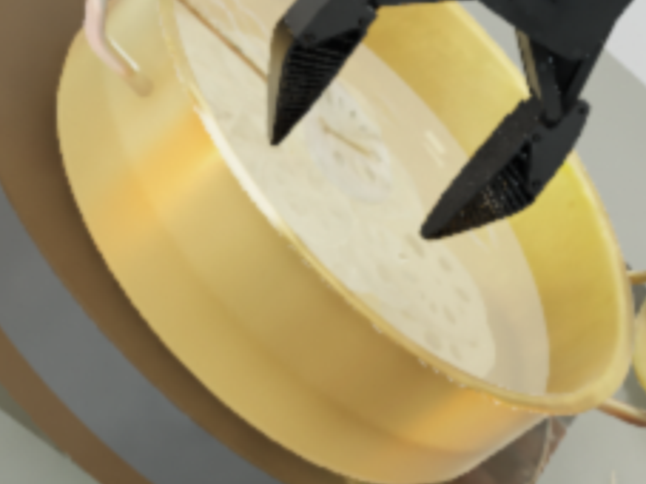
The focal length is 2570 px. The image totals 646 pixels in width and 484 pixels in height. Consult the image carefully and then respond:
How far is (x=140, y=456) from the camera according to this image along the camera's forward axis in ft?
3.781

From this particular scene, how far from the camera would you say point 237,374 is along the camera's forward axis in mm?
1140

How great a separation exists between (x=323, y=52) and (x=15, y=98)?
5.95 inches

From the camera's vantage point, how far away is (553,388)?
4.177 ft

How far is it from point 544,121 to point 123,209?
197 mm

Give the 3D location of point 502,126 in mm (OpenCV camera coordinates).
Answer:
(83, -54, 1195)

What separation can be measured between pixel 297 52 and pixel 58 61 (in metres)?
0.156

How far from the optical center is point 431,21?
1.358 meters

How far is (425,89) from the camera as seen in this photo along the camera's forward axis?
137.6 cm

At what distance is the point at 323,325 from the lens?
3.663 ft

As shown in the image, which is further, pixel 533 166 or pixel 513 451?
pixel 513 451

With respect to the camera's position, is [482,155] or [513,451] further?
[513,451]

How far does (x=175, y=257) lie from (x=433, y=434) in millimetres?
145

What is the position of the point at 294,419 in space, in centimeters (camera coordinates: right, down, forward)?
(-1.3, 7.9, 115.0)

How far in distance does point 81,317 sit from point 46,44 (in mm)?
167

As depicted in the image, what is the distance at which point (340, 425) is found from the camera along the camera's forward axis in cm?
115.2

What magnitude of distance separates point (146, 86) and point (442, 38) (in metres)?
0.270

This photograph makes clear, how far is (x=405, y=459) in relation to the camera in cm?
118.0

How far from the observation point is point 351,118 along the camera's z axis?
1300 mm

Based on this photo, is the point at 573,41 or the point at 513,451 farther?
the point at 513,451

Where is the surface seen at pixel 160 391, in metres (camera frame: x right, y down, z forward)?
(-0.071, 0.066, 1.133)
